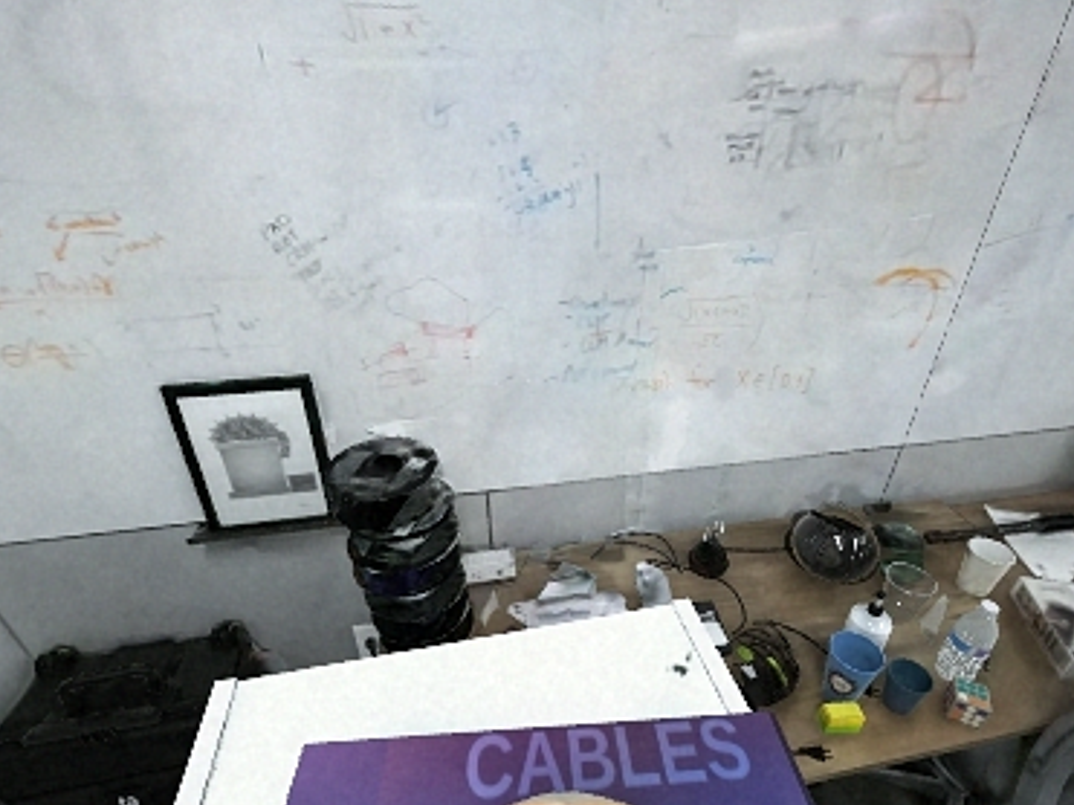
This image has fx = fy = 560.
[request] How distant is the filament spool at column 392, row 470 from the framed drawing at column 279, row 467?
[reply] Close to 27.0cm.
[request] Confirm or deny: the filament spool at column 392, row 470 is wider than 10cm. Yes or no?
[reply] yes
